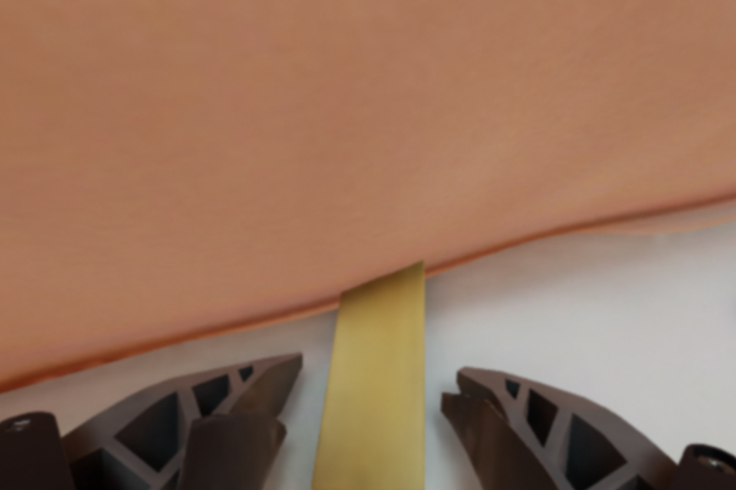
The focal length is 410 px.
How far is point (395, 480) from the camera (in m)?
0.103
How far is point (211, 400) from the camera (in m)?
0.090
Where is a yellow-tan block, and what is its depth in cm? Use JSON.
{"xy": [362, 400], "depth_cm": 11.6}
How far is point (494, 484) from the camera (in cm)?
7.8
